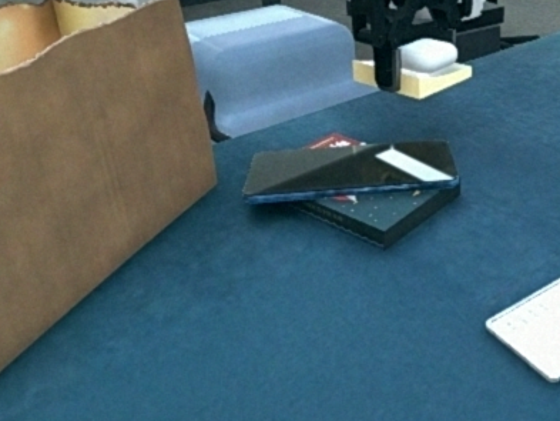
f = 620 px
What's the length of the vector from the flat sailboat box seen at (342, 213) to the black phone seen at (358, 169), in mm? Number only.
52

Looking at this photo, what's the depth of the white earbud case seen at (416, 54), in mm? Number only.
509

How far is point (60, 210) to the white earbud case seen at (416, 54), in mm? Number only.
285

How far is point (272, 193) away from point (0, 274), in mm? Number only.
172

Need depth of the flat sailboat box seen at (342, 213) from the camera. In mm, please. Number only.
459

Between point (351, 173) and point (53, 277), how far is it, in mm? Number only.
206

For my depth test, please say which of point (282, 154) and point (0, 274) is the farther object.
point (282, 154)

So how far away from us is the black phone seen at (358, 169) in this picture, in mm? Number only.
495

